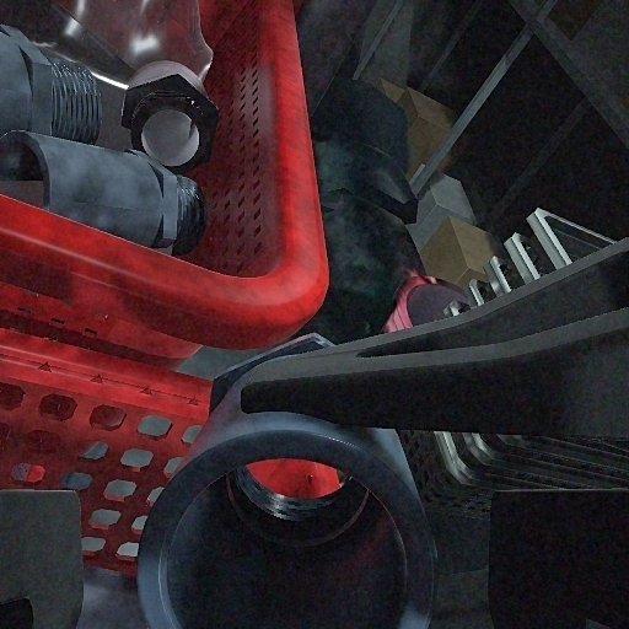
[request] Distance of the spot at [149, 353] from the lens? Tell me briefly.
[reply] 17.7cm.
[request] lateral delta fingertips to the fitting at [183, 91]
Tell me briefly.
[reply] 4.3cm left.
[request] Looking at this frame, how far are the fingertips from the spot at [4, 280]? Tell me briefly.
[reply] Around 8.3cm to the spot at [4, 280].
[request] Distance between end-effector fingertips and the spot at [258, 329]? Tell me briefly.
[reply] About 7.2cm from the spot at [258, 329].
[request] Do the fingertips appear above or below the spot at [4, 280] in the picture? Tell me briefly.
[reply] In the picture, the fingertips are below the spot at [4, 280].
